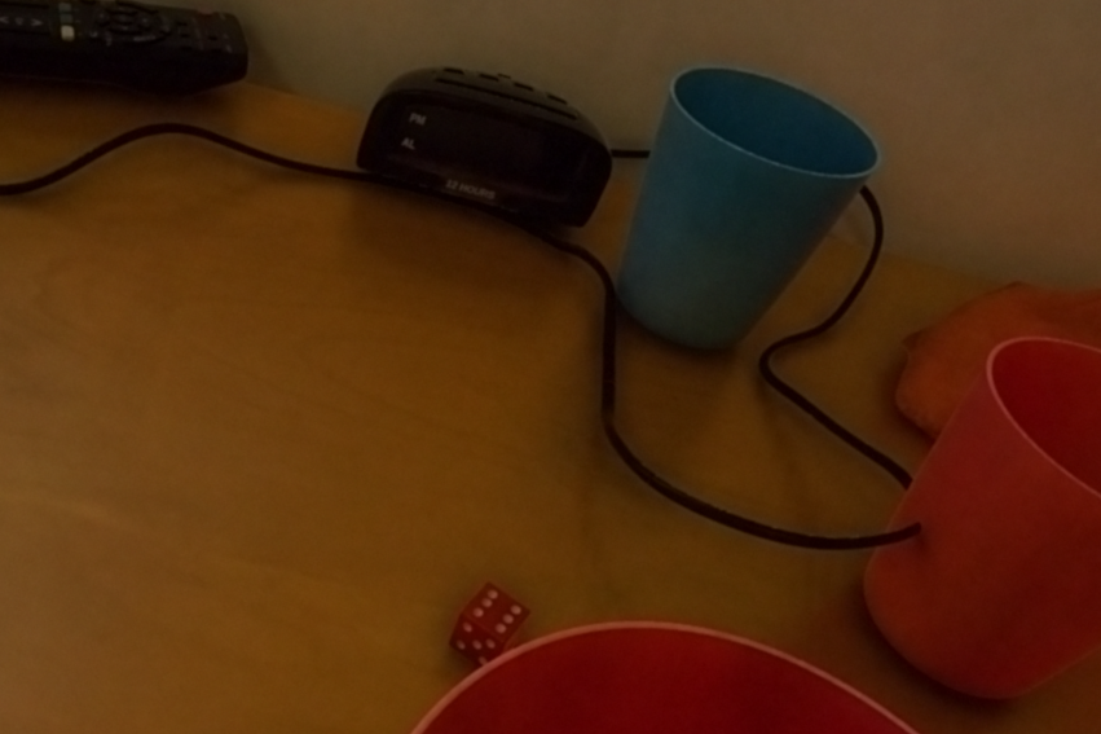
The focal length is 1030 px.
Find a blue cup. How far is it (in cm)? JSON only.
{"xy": [712, 269], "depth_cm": 36.6}
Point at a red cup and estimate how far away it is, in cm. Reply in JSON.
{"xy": [1093, 487], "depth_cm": 30.7}
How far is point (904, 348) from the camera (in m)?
0.419
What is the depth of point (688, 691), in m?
0.197
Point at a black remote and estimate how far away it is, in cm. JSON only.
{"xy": [23, 34], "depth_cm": 41.2}
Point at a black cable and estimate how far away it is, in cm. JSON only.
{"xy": [902, 536], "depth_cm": 28.3}
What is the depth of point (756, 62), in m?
0.467
